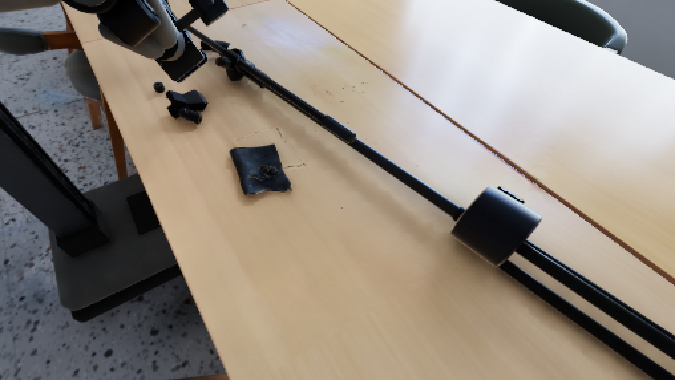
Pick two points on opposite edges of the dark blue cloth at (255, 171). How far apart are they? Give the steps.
True size ≈ 8.3 cm
Edge pixels: (239, 177), (281, 163)
Apparent size = √((281 − 239)² + (177 − 163)²) = 44 px
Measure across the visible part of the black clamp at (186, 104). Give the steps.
True size ≈ 7.3 cm
Edge pixels: (170, 100), (204, 109)
Apparent size = √((204 − 170)² + (109 − 100)²) = 35 px
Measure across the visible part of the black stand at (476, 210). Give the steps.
True size ≈ 8.6 cm
Edge pixels: (456, 239), (493, 187)
Apparent size = √((493 − 456)² + (239 − 187)²) = 64 px
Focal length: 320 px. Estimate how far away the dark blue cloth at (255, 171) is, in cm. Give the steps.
Distance from the camera = focal length × true size ÷ apparent size = 320 × 8.3 ÷ 44 = 60.4 cm
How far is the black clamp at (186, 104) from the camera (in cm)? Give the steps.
Distance from the camera = focal length × true size ÷ apparent size = 320 × 7.3 ÷ 35 = 66.7 cm
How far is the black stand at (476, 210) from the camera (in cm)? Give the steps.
Distance from the camera = focal length × true size ÷ apparent size = 320 × 8.6 ÷ 64 = 43.0 cm
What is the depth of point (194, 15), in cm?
47.1
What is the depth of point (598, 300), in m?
0.383
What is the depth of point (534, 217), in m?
0.407
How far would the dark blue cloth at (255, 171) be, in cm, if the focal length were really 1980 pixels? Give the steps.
Distance from the camera = focal length × true size ÷ apparent size = 1980 × 8.3 ÷ 44 = 373.5 cm
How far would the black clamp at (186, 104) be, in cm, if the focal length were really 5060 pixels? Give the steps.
Distance from the camera = focal length × true size ÷ apparent size = 5060 × 7.3 ÷ 35 = 1055.4 cm
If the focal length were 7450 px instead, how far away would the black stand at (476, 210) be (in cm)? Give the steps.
Distance from the camera = focal length × true size ÷ apparent size = 7450 × 8.6 ÷ 64 = 1001.1 cm
